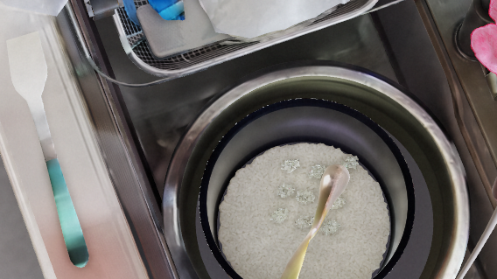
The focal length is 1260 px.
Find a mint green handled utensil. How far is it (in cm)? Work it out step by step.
Position in the image: (22, 54)
Edge pixels: (21, 36), (71, 262)
Size in pixels = √((71 - 21)² + (262 - 36)²) = 231 px
True size ≈ 24.7 cm
Depth = focal length × true size / size in pixels = 1260 × 24.7 / 231 = 134.7 cm
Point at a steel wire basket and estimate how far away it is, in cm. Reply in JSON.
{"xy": [225, 52], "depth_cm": 136.1}
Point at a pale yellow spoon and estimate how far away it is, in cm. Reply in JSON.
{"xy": [340, 175], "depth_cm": 145.5}
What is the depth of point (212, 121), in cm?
143.6
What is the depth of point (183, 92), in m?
1.54
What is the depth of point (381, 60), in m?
1.55
